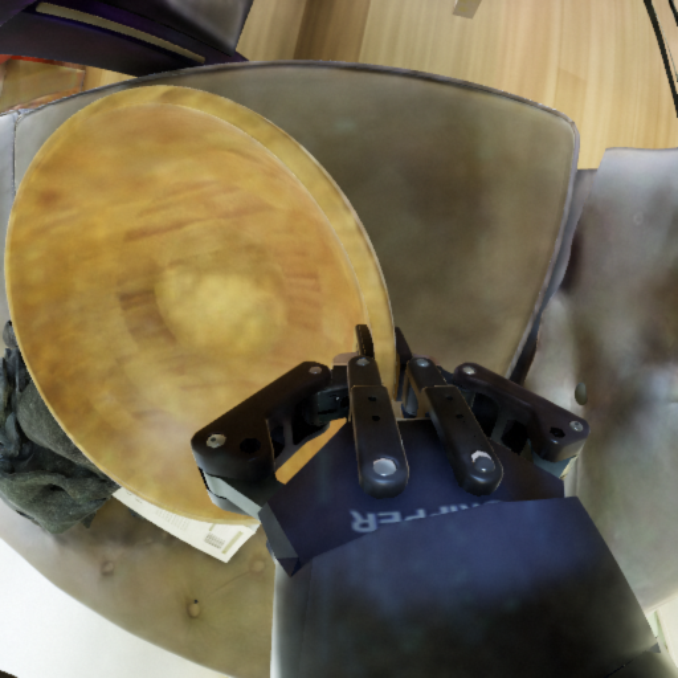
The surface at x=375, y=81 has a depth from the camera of 0.232 m.
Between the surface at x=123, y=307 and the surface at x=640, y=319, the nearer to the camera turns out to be the surface at x=640, y=319.
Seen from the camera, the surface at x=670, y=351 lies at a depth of 0.147 m.
